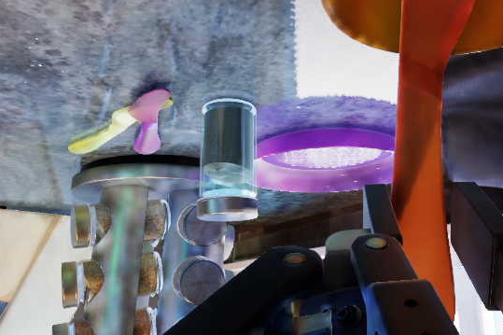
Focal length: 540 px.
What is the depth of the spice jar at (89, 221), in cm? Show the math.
Actual size ≈ 4.1 cm
Endpoints: (89, 205), (91, 246)
Size in the image = sqrt((91 - 89)^2 + (246 - 205)^2) = 41 px
Depth = focal length * actual size / size in the image = 540 * 4.1 / 41 = 54.0 cm
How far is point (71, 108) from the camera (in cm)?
43.0
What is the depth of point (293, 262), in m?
0.113
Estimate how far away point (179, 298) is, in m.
0.545
